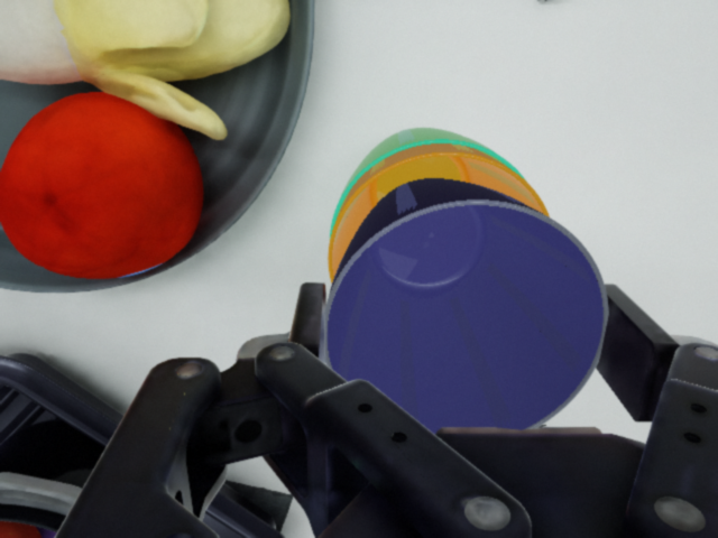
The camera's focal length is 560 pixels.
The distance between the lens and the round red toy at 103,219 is 20.3 centimeters.
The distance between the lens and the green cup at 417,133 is 20.7 centimeters.
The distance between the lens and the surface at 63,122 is 20.1 centimeters.
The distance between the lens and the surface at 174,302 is 31.0 centimeters.
